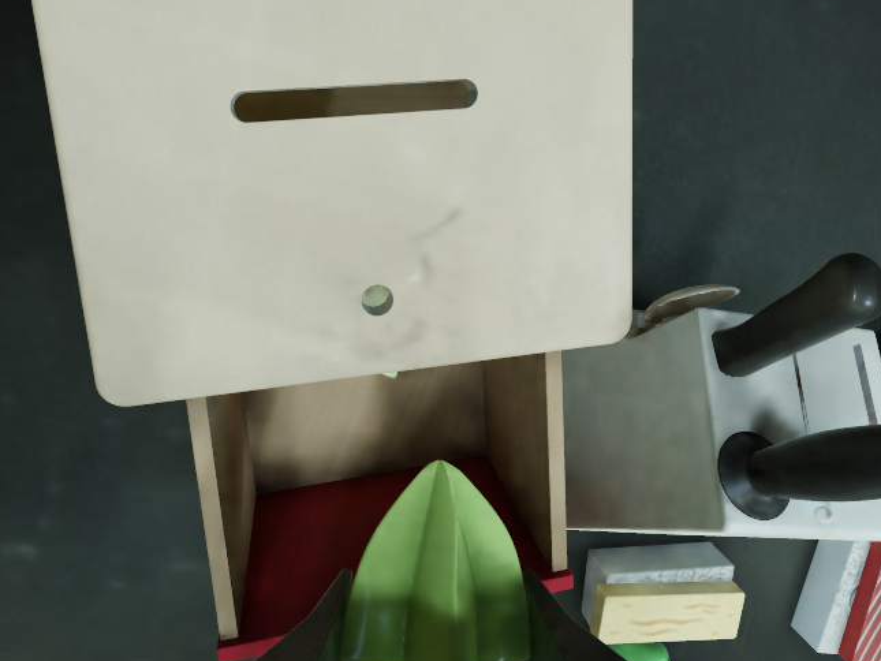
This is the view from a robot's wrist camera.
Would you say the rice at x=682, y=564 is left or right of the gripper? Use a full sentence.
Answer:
Relative to the end effector, the rice at x=682, y=564 falls on the right.
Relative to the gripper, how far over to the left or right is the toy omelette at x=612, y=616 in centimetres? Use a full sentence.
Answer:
The left/right gap between the gripper fingers and the toy omelette at x=612, y=616 measures 8.3 centimeters right.
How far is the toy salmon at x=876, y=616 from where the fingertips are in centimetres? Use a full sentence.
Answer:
The toy salmon at x=876, y=616 lies roughly 29.4 centimeters from the fingertips.
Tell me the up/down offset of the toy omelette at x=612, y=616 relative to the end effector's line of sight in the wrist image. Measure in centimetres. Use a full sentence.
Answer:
From the hand camera's perspective, the toy omelette at x=612, y=616 is offset from the gripper centerline by 6.8 centimeters down.
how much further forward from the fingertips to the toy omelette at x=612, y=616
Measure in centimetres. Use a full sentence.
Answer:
Moving straight along its axis, the tool tip reaches the level of the toy omelette at x=612, y=616 after 13.1 centimeters.
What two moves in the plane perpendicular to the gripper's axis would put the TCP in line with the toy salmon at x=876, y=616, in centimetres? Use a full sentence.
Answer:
The in-plane displacement from the gripper axis to the toy salmon at x=876, y=616 amounts to 22.9 centimeters right and 8.4 centimeters down.
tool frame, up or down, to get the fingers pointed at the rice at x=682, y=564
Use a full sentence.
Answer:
To aim directly at the rice at x=682, y=564, the end effector must shift, in its own frame, down.
